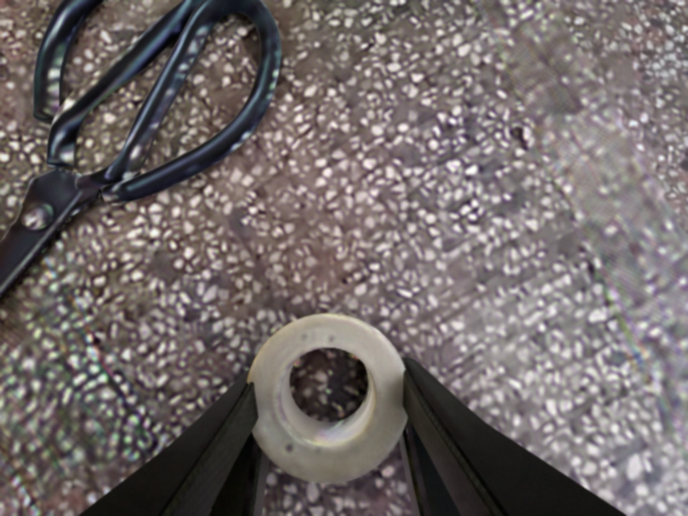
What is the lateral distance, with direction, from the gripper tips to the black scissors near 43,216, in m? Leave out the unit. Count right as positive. -0.086
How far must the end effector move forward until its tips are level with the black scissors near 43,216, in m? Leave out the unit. 0.031
